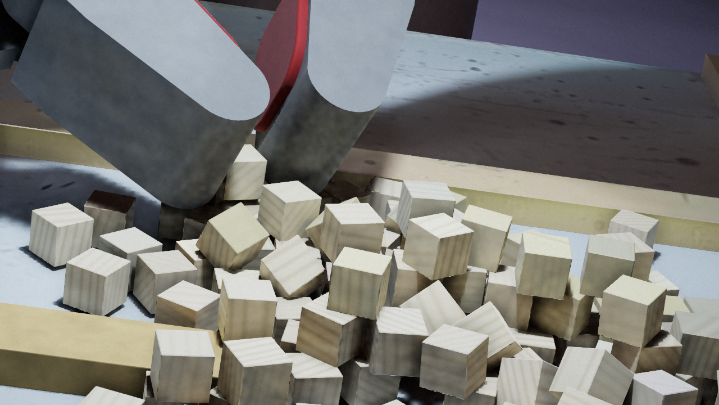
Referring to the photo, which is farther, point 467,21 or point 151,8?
point 467,21

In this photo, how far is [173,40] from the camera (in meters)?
0.375

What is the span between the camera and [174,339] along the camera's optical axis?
0.321 meters

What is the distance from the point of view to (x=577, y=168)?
49.3 cm

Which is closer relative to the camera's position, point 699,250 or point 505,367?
point 505,367

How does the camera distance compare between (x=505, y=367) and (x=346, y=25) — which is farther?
(x=346, y=25)

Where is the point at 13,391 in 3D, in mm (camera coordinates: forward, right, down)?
(335, -66, 36)

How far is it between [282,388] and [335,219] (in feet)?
0.165

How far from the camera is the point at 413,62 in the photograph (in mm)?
560

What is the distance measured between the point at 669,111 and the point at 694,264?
119 mm

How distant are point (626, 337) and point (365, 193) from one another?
9.7 cm

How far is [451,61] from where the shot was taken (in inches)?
22.32

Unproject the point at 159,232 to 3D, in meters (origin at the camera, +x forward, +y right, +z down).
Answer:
(0.406, -0.047, 0.007)

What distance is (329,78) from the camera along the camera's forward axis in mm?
388

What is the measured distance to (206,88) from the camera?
371mm

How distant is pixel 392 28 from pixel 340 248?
0.224 ft

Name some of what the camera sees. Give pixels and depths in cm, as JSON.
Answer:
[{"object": "wooden cube", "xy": [251, 364], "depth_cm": 31.6}]

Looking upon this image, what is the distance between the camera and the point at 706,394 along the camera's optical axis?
37.1cm
